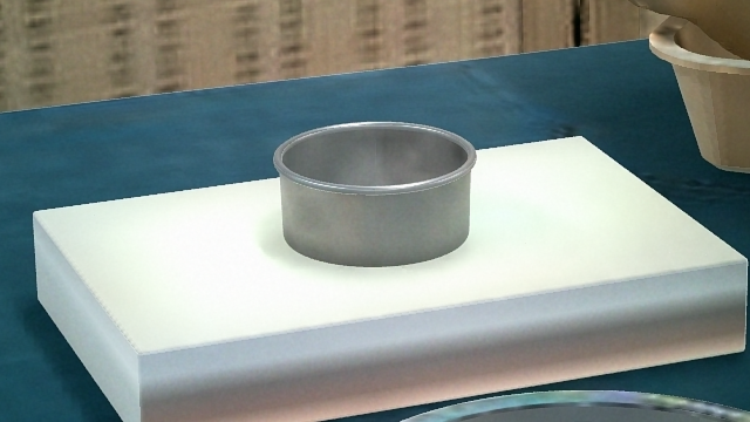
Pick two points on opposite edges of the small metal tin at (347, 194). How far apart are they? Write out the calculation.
Actual size ≈ 4.7 cm
Endpoints: (281, 194), (469, 194)
Apparent size = 469 - 281 = 188 px
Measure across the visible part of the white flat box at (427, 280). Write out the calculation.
Actual size ≈ 16.5 cm
Endpoints: (61, 332), (722, 240)
Apparent size = √((722 - 61)² + (332 - 240)²) = 667 px
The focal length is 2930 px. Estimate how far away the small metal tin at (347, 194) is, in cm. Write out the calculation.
Distance from the camera = focal length × actual size / apparent size = 2930 × 4.7 / 188 = 73.2 cm
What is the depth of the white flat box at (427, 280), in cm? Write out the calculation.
Distance from the camera = focal length × actual size / apparent size = 2930 × 16.5 / 667 = 72.5 cm
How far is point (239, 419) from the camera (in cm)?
68.3
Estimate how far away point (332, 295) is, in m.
0.698
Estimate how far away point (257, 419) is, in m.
0.684
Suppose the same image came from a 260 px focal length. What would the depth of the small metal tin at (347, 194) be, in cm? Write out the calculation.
Distance from the camera = focal length × actual size / apparent size = 260 × 4.7 / 188 = 6.5 cm
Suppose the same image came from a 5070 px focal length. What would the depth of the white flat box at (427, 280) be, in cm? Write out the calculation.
Distance from the camera = focal length × actual size / apparent size = 5070 × 16.5 / 667 = 125.4 cm
